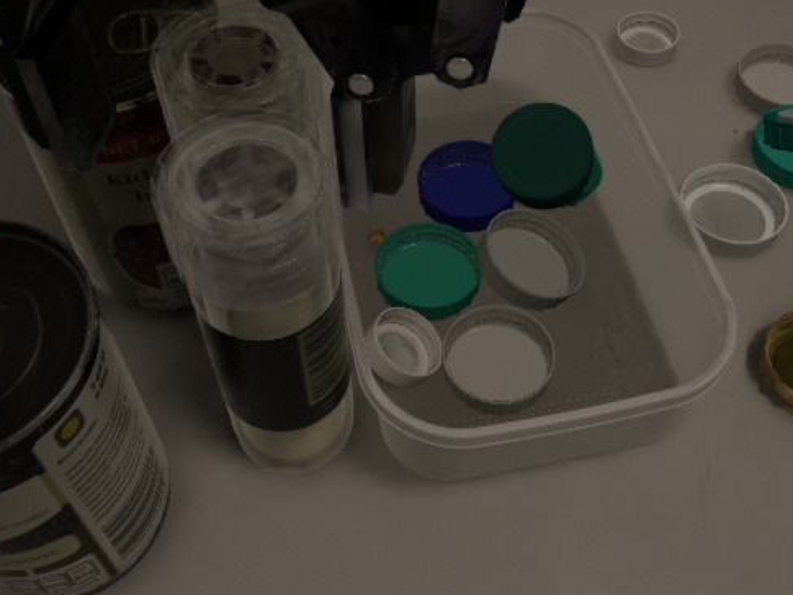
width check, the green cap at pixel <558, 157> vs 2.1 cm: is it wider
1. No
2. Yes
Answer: 2
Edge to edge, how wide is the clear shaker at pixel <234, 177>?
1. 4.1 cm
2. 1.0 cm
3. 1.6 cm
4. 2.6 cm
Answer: 1
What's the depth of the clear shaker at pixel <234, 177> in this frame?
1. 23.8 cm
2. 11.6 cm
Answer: 1
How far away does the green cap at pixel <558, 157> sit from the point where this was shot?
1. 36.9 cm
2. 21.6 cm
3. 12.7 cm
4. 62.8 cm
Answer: 1
